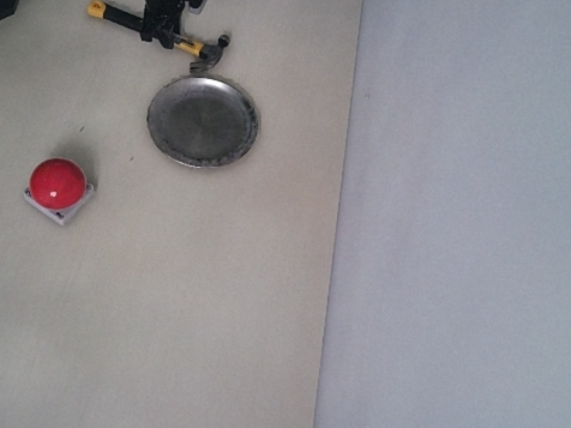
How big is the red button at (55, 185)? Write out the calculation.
True size: about 9.6 cm
Edge pixels: (33, 169), (82, 204)
Apparent size = sqrt((82 - 33)^2 + (204 - 169)^2) = 60 px
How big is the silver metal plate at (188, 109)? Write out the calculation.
True size: about 20.3 cm
Edge pixels: (146, 122), (257, 122)
Apparent size = 257 - 146 = 111 px
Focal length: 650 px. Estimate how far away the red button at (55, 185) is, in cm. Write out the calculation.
Distance = focal length * true size / apparent size = 650 * 9.6 / 60 = 104.0 cm
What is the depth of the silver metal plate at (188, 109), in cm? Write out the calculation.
Distance = focal length * true size / apparent size = 650 * 20.3 / 111 = 118.9 cm
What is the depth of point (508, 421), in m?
0.42
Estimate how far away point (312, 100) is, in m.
1.25
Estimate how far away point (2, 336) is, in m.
0.95
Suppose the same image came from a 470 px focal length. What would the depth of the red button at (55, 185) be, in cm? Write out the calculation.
Distance = focal length * true size / apparent size = 470 * 9.6 / 60 = 75.2 cm
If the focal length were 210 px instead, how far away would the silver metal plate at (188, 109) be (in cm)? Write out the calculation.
Distance = focal length * true size / apparent size = 210 * 20.3 / 111 = 38.4 cm
